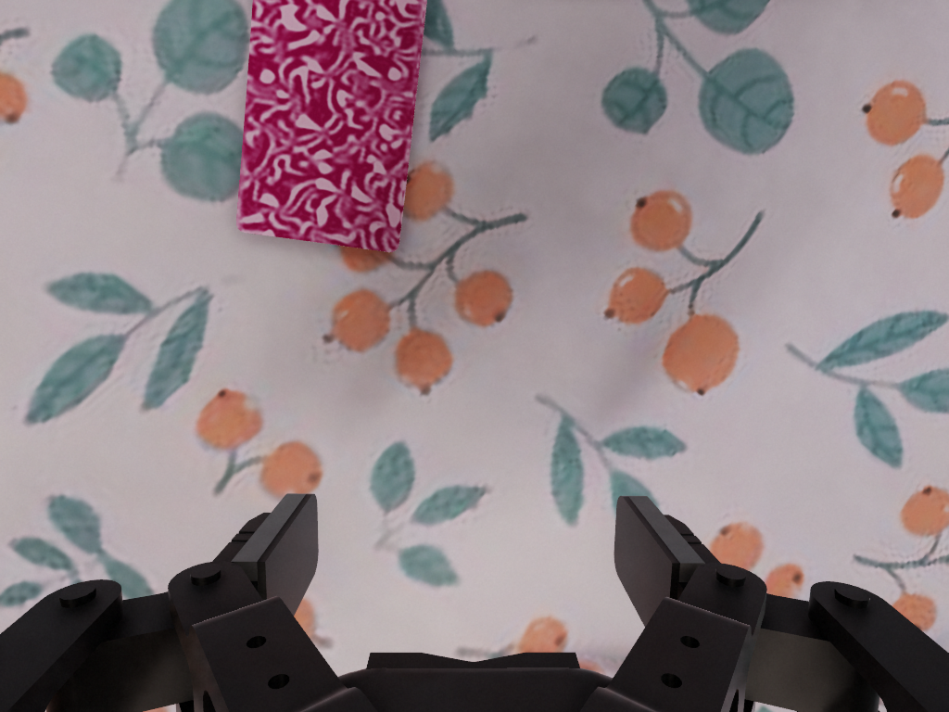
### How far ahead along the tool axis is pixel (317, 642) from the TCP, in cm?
5.7 cm.

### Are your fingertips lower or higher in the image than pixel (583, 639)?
Higher.

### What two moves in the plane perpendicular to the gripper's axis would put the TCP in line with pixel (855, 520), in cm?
Right by 15.3 cm, then down by 2.8 cm.

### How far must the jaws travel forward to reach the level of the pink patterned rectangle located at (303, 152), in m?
0.056 m.

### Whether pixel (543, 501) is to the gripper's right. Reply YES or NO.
YES.

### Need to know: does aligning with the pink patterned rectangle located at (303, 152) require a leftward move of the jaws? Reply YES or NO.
YES.

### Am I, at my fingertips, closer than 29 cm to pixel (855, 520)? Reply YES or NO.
YES.

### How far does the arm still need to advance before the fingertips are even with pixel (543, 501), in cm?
5.8 cm.

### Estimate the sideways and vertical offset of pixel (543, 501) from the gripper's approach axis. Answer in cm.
Right by 3.0 cm, then down by 1.9 cm.

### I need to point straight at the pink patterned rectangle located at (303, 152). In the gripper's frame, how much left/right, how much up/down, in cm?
Left by 5.6 cm, then up by 10.9 cm.

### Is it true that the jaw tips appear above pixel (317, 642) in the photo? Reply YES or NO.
YES.

